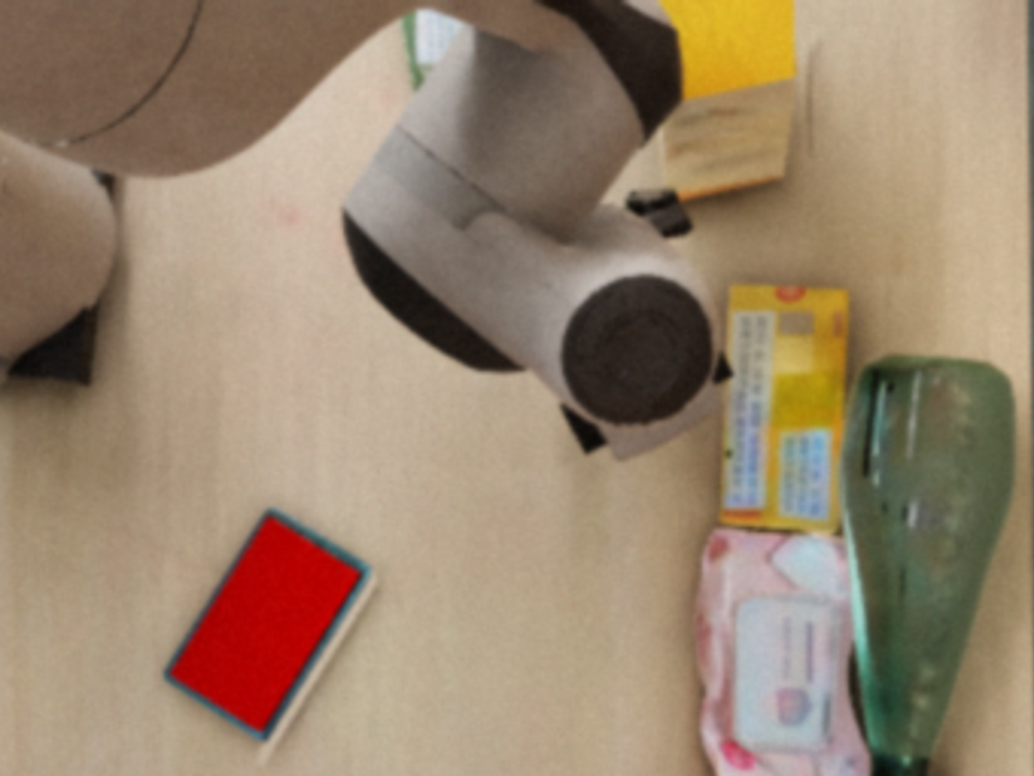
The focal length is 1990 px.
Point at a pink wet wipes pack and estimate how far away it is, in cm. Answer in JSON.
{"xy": [755, 637], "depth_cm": 118.6}
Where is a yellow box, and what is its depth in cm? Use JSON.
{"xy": [792, 454], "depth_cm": 121.1}
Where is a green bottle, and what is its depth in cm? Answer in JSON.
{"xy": [907, 439], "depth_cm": 113.1}
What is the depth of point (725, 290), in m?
1.24
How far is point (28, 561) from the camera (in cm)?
124.4
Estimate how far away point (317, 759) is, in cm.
122.9
